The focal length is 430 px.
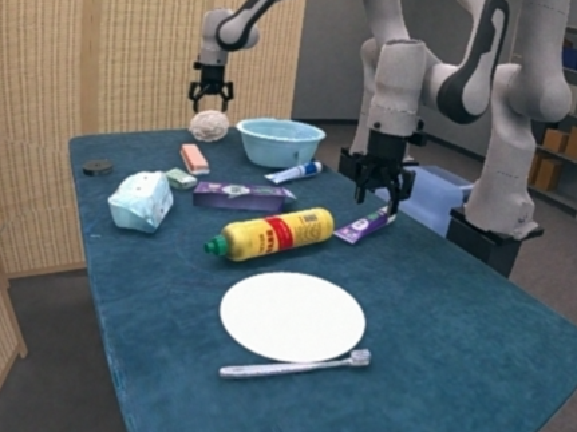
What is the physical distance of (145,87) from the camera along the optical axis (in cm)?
167.6

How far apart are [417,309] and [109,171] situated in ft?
2.603

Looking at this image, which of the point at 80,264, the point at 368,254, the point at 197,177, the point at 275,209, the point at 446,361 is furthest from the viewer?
the point at 80,264

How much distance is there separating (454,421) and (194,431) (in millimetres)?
290

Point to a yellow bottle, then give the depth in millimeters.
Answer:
[267,236], 692 millimeters

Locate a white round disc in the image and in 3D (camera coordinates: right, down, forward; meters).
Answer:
(284, 310), at (-0.006, 0.133, 0.583)

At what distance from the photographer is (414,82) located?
2.315 feet

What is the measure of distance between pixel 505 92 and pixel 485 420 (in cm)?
70.5

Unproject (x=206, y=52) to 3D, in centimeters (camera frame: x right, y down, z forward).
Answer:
(-25.3, -50.2, 122.7)

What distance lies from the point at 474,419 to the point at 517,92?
0.673m

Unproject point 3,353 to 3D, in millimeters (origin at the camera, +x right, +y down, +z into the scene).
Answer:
(-969, 450, 1159)

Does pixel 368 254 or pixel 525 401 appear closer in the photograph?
pixel 525 401

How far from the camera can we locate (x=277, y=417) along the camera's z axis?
0.415 meters

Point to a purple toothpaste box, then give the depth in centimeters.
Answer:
(249, 199), 88.5 centimeters

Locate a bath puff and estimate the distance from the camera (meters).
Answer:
(208, 123), 1.305 meters

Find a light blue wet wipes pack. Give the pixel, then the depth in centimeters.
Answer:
[150, 203], 74.7 centimeters

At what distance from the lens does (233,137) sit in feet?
4.704

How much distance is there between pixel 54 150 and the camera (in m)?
1.550

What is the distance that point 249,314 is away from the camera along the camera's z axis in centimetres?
56.6

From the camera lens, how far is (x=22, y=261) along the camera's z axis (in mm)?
1654

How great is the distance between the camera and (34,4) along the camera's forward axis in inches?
50.09

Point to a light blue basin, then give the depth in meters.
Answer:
(263, 151), 1.136 meters

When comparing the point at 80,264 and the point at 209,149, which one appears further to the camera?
the point at 80,264
